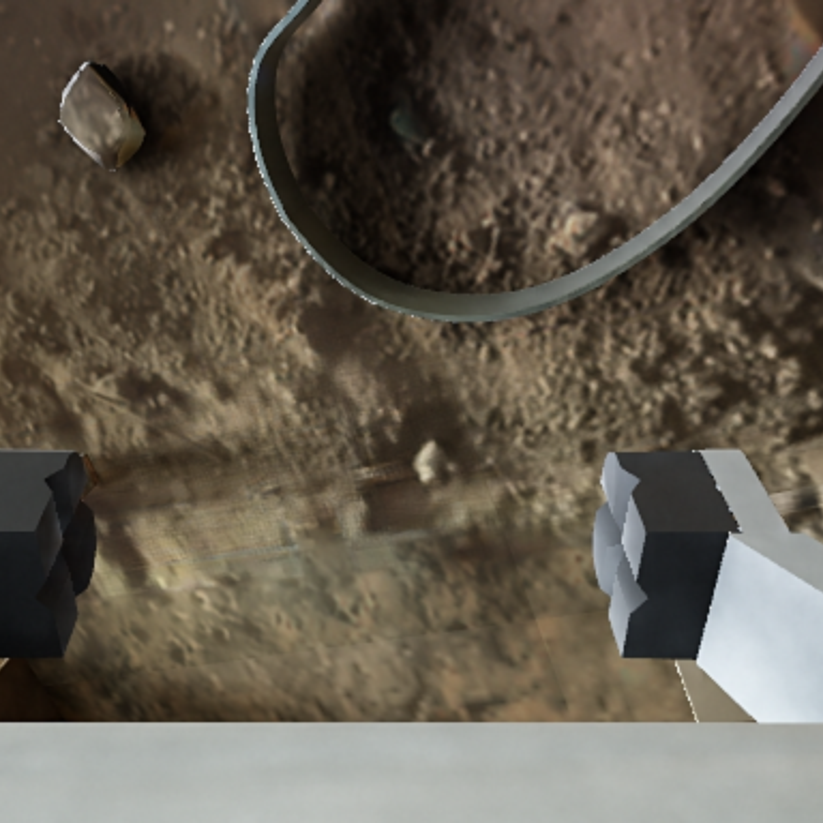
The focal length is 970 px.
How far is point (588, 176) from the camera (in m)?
0.381
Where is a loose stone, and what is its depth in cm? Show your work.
Position in the image: (91, 110)
Edges: (77, 141), (126, 92)
Size in the image = sqrt((126 - 77)^2 + (141 - 92)^2) = 69 px
Real size ≈ 3.0 cm
Distance from the camera = focal length * real size / size in the image = 970 * 3.0 / 69 = 42.2 cm
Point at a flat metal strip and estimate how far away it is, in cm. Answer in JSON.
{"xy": [260, 129], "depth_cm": 38.1}
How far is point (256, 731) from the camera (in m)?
0.065
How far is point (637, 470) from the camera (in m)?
0.106
